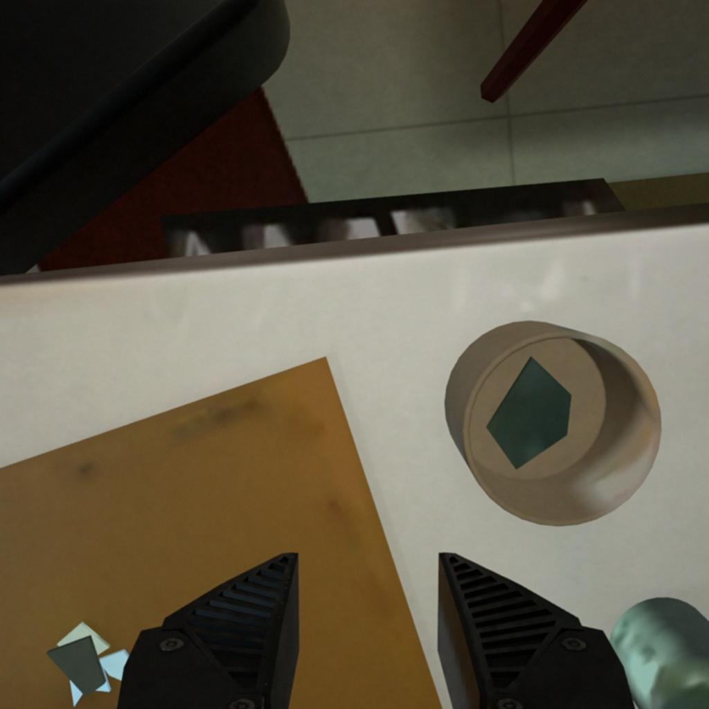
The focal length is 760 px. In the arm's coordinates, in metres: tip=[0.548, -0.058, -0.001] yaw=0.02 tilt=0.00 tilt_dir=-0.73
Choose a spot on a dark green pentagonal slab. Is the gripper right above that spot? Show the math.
Dark green pentagonal slab: pixel (530, 434)
Where the gripper would land: (364, 517)
Error right in the picture ≈ 0.057 m
Error up in the picture ≈ 0.031 m
Picture right, in the arm's axes = (cos(yaw), sin(yaw)) = (cos(0.02), sin(0.02)) = (1.000, 0.020)
Picture up, in the arm's axes = (-sin(yaw), cos(yaw)) = (-0.020, 1.000)
Move = error right × picture right + error up × picture up = 0.057 × (1.000, 0.020) + 0.031 × (-0.020, 1.000) = (0.056, 0.032) m
Goal = tip + move = (0.548, -0.058) + (0.056, 0.032) = (0.604, -0.026) m
Length of the move = √(0.056² + 0.032²) = 0.064 m
Lined up (within 0.02 m)? 0.064 ≥ 0.02, so no
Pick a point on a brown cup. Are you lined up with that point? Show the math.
Brown cup: pixel (626, 450)
Where the gripper would land: (364, 517)
Error right in the picture ≈ 0.082 m
Error up in the picture ≈ 0.031 m
Picture right, in the arm's axes = (cos(yaw), sin(yaw)) = (cos(0.02), sin(0.02)) = (1.000, 0.020)
Picture up, in the arm's axes = (-sin(yaw), cos(yaw)) = (-0.020, 1.000)
Move = error right × picture right + error up × picture up = 0.082 × (1.000, 0.020) + 0.031 × (-0.020, 1.000) = (0.081, 0.033) m
Goal = tip + move = (0.548, -0.058) + (0.081, 0.033) = (0.629, -0.025) m
Length of the move = √(0.081² + 0.033²) = 0.087 m
Lined up (within 0.02 m)? 0.087 ≥ 0.02, so no
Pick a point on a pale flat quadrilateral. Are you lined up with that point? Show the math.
Pale flat quadrilateral: pixel (83, 630)
Where the gripper would land: (364, 517)
Error right in the picture ≈ -0.101 m
Error up in the picture ≈ -0.040 m
Picture right, in the arm's axes = (cos(yaw), sin(yaw)) = (cos(0.02), sin(0.02)) = (1.000, 0.020)
Picture up, in the arm's axes = (-sin(yaw), cos(yaw)) = (-0.020, 1.000)
Move = error right × picture right + error up × picture up = -0.101 × (1.000, 0.020) + (-0.040) × (-0.020, 1.000) = (-0.100, -0.042) m
Goal = tip + move = (0.548, -0.058) + (-0.100, -0.042) = (0.448, -0.100) m
Length of the move = √((-0.100)² + (-0.042)²) = 0.108 m
Lined up (within 0.02 m)? 0.108 ≥ 0.02, so no
